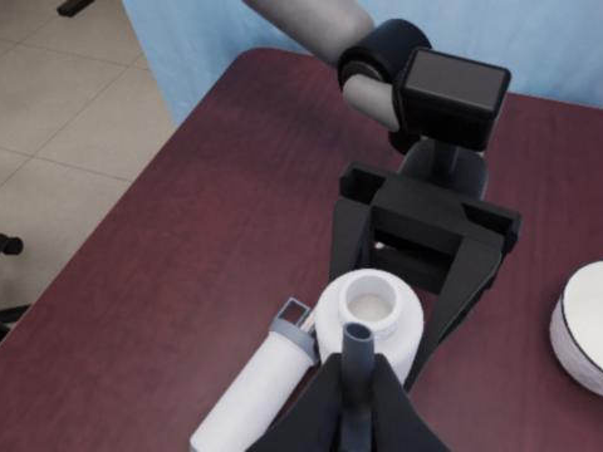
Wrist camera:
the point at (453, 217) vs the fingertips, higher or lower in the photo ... higher
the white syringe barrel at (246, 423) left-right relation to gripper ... left
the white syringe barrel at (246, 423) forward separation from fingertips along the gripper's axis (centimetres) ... 14
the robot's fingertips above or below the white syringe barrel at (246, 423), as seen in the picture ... above
